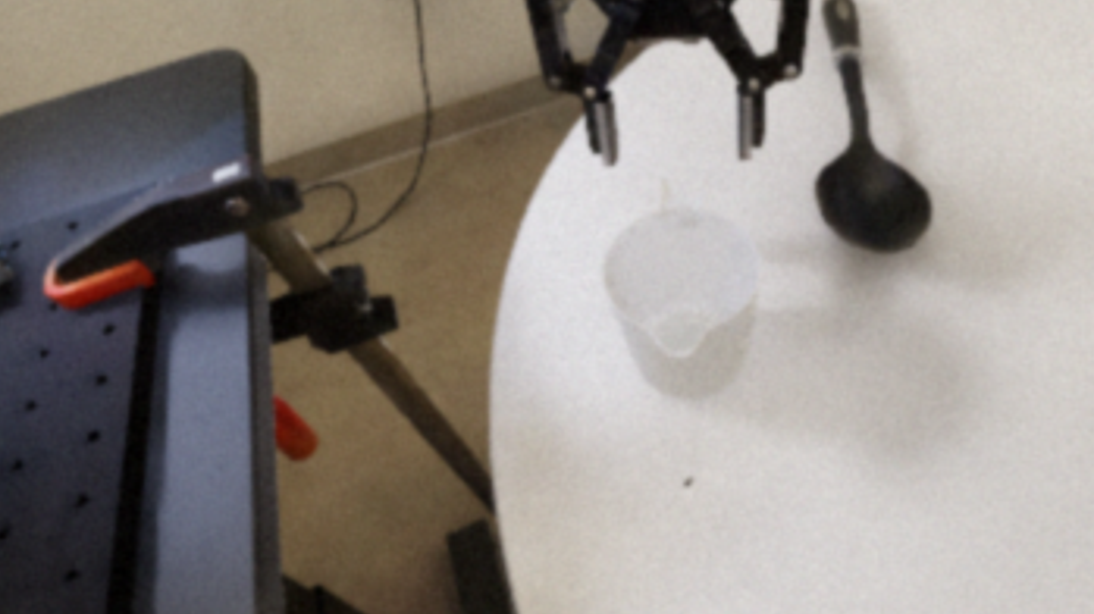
I'm about to grab the clear measuring cup. How wide is it? Report lengths in meters.
0.083 m wide.
Quick one: depth of the black spoon near x=860, y=176? Report lengths in meters.
Around 0.493 m.
Between the clear measuring cup near x=675, y=296 and the black spoon near x=860, y=176, what's the distance? Report lengths in meters.
Straight line: 0.160 m.
